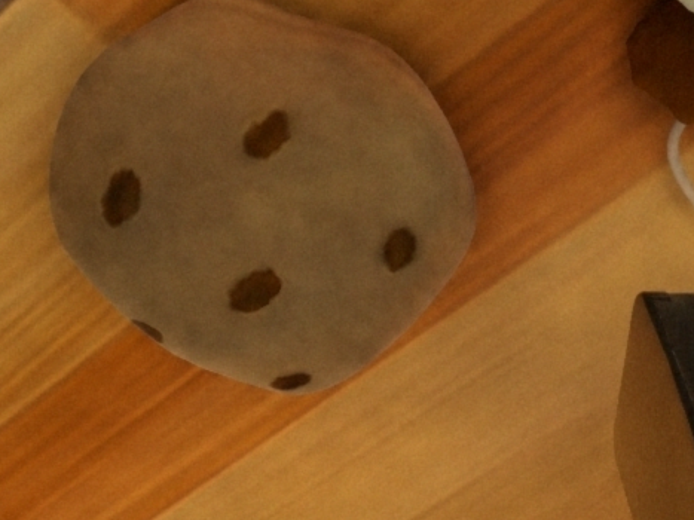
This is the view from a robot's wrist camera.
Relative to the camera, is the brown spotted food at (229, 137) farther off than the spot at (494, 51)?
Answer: no
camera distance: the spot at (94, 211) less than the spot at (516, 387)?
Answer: yes
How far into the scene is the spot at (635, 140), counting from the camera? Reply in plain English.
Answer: In camera coordinates, the spot at (635, 140) has a depth of 6.8 inches.
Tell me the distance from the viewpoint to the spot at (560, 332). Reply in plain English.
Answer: Judging by eye, the spot at (560, 332) is 7.5 inches from the camera.
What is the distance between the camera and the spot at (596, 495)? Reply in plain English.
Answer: The camera sees the spot at (596, 495) at a depth of 8.3 inches.
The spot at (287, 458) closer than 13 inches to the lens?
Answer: yes
